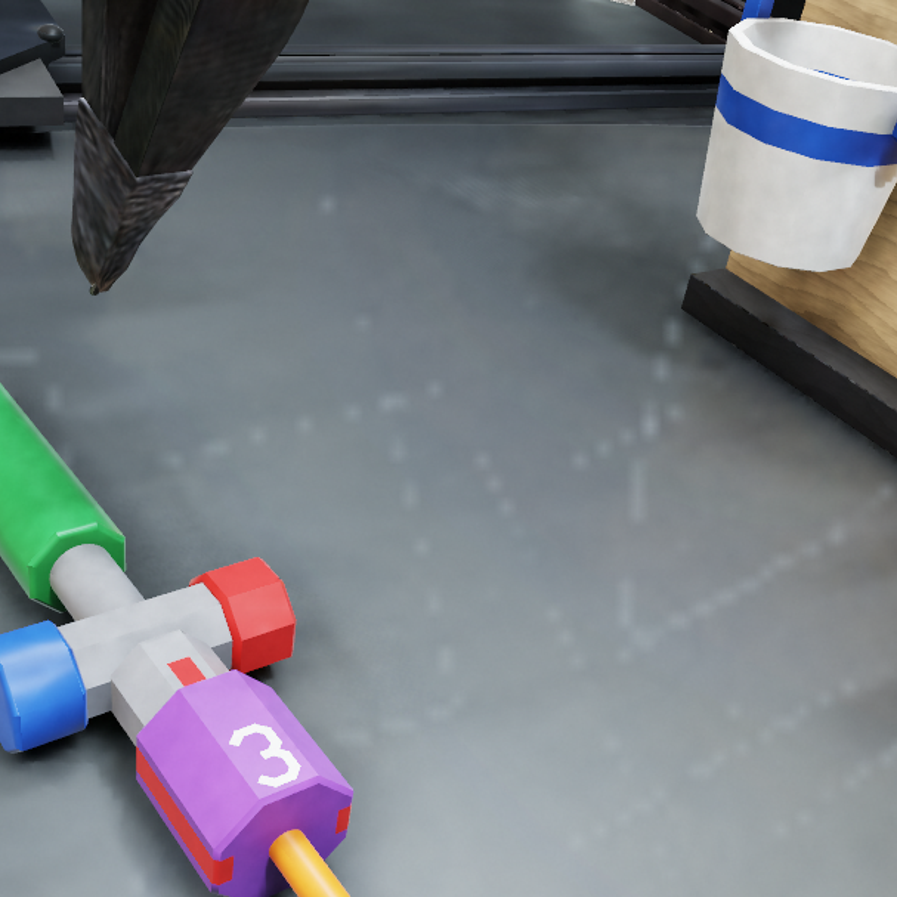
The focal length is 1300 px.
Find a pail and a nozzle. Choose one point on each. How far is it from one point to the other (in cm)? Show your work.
Pail: at (782, 118), depth ≈ 29.7 cm
Nozzle: at (260, 822), depth ≈ 18.9 cm
Offset across the image ≈ 17.5 cm
Depth offset = 29.7 − 18.9 = 10.8 cm
Total distance = √(offset across the image² + depth offset²) = √(17.5² + 10.8²) = 20.6 cm
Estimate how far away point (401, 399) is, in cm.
32.7
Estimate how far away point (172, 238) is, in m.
0.381
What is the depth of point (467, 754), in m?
0.234
